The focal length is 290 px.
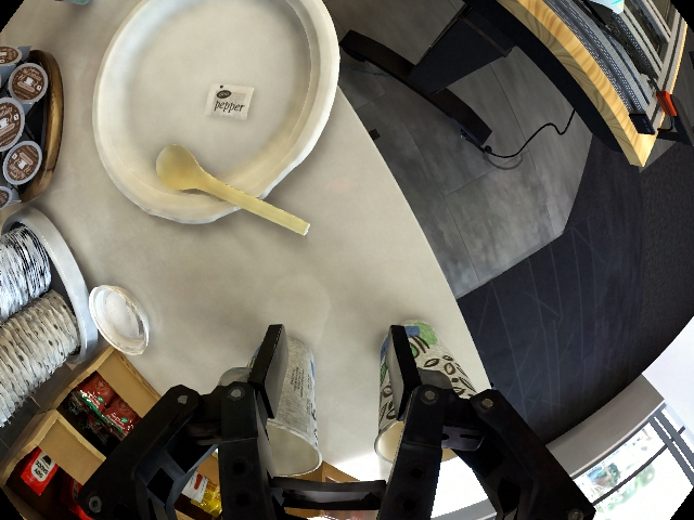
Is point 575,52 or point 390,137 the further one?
point 390,137

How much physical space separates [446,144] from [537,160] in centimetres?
44.7

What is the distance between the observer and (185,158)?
0.196m

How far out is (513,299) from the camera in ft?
4.113

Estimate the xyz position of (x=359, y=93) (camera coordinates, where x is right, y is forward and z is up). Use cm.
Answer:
(4.6, 92.4, 60.9)

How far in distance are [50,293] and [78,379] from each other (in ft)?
0.387

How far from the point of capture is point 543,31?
0.212 m

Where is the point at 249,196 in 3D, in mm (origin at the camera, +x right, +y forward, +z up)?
(-69, 193, 45)

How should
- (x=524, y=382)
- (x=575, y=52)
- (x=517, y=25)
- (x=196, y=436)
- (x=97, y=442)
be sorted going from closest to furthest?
(x=196, y=436) < (x=575, y=52) < (x=517, y=25) < (x=97, y=442) < (x=524, y=382)

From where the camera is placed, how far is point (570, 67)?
0.762ft

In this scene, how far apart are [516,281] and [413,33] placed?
118.6 centimetres

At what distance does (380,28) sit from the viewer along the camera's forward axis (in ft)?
2.691

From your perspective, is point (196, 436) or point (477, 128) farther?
point (477, 128)

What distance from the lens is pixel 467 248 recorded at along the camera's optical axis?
1.152m

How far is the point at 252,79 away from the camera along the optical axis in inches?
7.07

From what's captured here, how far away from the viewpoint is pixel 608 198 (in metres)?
1.045

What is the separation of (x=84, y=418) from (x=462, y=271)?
4.333ft
